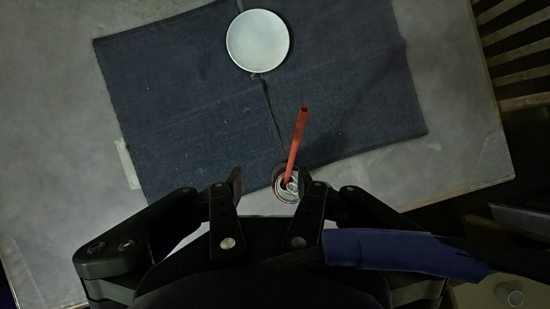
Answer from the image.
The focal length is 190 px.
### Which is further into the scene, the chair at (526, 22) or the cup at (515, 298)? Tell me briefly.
The cup lies farther out.

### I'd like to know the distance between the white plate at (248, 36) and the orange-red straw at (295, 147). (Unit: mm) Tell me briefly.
Best guess: 328 mm.

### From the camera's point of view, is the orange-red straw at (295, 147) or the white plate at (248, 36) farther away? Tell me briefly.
The white plate is the more distant one.

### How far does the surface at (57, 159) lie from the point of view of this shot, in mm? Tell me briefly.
Its depth is about 427 mm.

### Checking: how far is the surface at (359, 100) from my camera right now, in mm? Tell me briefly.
I'd say 437 mm.

